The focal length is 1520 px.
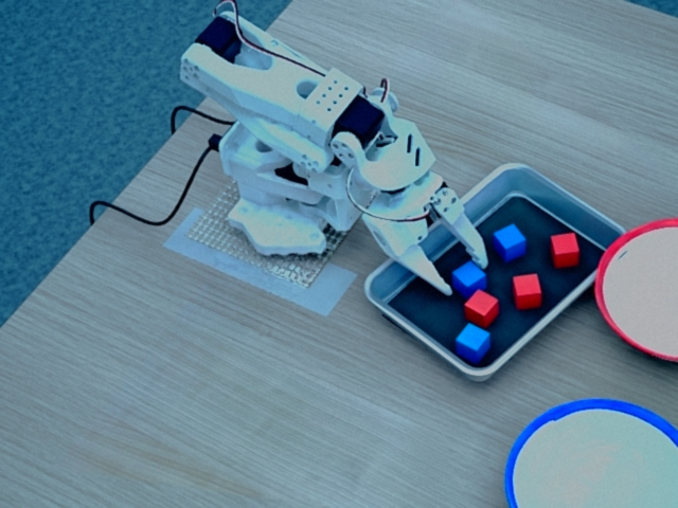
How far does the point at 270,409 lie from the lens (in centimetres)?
119.8

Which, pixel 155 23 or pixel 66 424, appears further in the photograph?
pixel 155 23

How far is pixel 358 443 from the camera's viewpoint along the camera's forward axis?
1.171 m

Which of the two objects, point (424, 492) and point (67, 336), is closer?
point (424, 492)

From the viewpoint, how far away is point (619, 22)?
4.715ft

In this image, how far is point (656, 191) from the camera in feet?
4.276

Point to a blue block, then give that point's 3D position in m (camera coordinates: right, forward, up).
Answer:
(470, 341), at (0.104, 1.195, -0.069)

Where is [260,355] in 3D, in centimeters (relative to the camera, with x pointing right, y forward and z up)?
(-6.4, 123.2, -8.2)

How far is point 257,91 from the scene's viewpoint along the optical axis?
115.8 cm

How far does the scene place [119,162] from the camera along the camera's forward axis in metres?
2.401

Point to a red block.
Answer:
[528, 288]

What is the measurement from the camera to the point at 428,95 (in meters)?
1.399

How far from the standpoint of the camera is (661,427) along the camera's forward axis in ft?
3.668

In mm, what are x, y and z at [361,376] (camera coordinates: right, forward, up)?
(18, 1210, -97)

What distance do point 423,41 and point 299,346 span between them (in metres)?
0.366

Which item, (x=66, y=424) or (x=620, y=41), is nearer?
(x=66, y=424)

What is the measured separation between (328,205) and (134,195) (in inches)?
7.78

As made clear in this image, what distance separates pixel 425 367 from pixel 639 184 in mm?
262

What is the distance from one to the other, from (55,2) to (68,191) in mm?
450
